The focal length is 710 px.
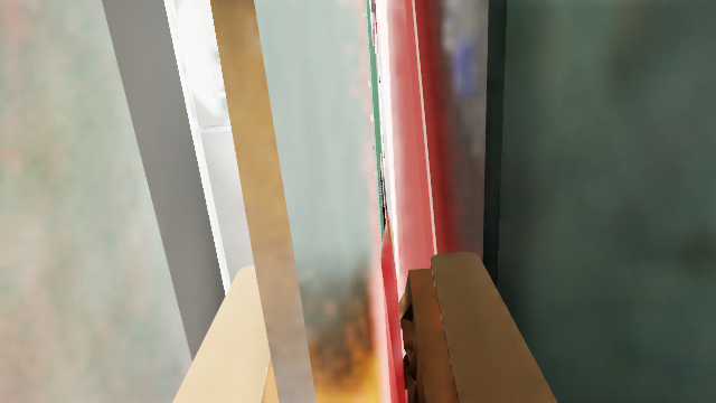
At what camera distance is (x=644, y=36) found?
6.8cm

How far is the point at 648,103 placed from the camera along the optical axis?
72 millimetres

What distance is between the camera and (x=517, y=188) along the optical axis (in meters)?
0.08

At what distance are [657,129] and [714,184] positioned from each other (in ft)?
0.03

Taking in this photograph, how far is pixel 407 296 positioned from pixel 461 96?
0.131 ft

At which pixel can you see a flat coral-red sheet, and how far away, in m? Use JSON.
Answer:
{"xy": [403, 37], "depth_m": 0.141}

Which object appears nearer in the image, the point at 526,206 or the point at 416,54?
the point at 526,206

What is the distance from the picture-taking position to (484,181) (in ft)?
0.26

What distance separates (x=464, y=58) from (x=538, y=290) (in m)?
0.03

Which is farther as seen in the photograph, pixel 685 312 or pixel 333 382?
pixel 685 312

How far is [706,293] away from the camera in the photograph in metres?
0.08

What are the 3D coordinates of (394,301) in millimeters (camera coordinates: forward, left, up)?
(487, -25, -69)

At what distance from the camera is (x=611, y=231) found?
8.0cm

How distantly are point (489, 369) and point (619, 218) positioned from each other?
3.9 centimetres

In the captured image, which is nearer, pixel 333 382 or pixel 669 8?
pixel 333 382

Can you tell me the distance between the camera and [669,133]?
0.242 ft

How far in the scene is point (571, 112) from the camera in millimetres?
72

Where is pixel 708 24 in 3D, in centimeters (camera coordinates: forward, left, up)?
(6.8, -3.4, 1.7)
